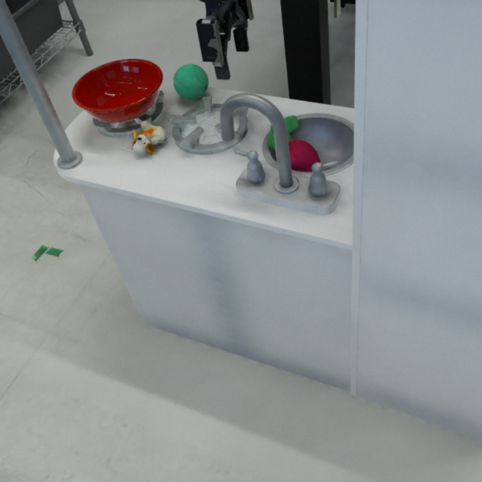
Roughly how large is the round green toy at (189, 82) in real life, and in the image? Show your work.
True size ≈ 6.5 cm
Edge pixels: (178, 94), (203, 68)
Apparent size = sqrt((203 - 178)^2 + (94 - 68)^2) = 36 px
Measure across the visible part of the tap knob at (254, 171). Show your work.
True size ≈ 5.3 cm
Edge pixels: (245, 151), (260, 183)
Apparent size = sqrt((260 - 245)^2 + (183 - 151)^2) = 35 px
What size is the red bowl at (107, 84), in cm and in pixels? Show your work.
True size ≈ 15.6 cm
Edge pixels: (72, 91), (159, 91)
Apparent size = 159 - 72 = 87 px
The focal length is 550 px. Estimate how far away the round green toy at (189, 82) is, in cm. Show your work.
Depth = focal length * true size / apparent size = 550 * 6.5 / 36 = 99.3 cm
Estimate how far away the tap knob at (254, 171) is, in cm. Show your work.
Depth = focal length * true size / apparent size = 550 * 5.3 / 35 = 83.3 cm
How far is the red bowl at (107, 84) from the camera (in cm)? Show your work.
Depth = focal length * true size / apparent size = 550 * 15.6 / 87 = 98.6 cm
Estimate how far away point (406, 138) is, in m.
0.590
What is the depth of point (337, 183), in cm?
81.2
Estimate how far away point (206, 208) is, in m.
0.832
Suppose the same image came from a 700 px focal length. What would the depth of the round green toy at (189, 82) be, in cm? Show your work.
Depth = focal length * true size / apparent size = 700 * 6.5 / 36 = 126.4 cm
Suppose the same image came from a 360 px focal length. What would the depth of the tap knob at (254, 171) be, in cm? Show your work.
Depth = focal length * true size / apparent size = 360 * 5.3 / 35 = 54.5 cm
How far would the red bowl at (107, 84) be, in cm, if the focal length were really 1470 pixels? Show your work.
Depth = focal length * true size / apparent size = 1470 * 15.6 / 87 = 263.6 cm
